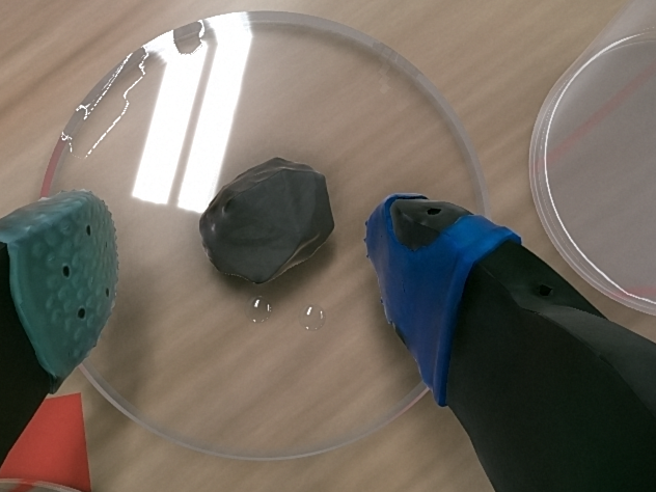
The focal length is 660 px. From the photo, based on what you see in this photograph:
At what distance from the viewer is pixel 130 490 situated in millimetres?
130

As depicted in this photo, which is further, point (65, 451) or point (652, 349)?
point (65, 451)

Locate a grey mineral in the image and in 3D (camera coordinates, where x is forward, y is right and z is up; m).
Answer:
(297, 220), at (0.123, -0.006, 0.005)

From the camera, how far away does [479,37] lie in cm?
14.8

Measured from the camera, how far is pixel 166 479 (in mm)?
131

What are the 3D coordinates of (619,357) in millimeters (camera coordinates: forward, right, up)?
(66, 28, -11)

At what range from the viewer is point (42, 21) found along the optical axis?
0.468 ft

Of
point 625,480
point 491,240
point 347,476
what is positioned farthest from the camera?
point 347,476

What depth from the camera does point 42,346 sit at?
0.10m

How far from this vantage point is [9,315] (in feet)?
0.30

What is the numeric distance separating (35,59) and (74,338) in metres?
0.07

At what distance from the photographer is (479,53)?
14.7 cm

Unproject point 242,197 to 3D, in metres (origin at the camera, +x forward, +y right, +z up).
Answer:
(0.121, -0.016, 0.009)

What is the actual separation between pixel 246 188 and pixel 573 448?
0.07 metres

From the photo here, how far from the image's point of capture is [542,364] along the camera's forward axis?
79 mm

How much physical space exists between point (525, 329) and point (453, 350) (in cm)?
1.9

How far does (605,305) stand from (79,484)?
0.11 m

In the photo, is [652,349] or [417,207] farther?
[417,207]
